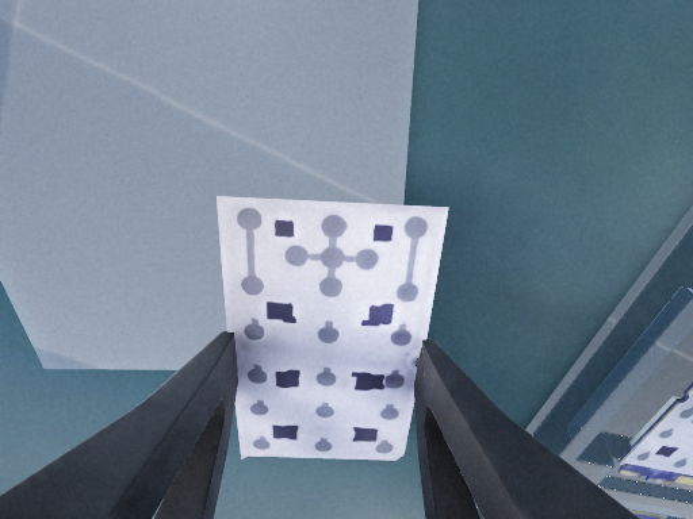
> distance the surface at (339, 312) and the surface at (492, 293)
Tell me briefly.
Best guess: 7.4 centimetres.
> Is the surface at (674, 87) less than 21 centimetres away from where the picture was taken? True or false?
true
> Give me the depth of the surface at (492, 293). Tell me briefly.
About 15.9 centimetres from the camera.
> Out of the surface at (225, 273) and the surface at (428, 189), which one is the farther away? Answer in a sentence.
I think the surface at (428, 189).
> Say which is nearer to the lens: the surface at (665, 30) or the surface at (643, 438). Answer in a sentence.
That's the surface at (665, 30).
> What distance is the surface at (339, 312) from the camera at? Tell me briefly.
10.3 centimetres from the camera.
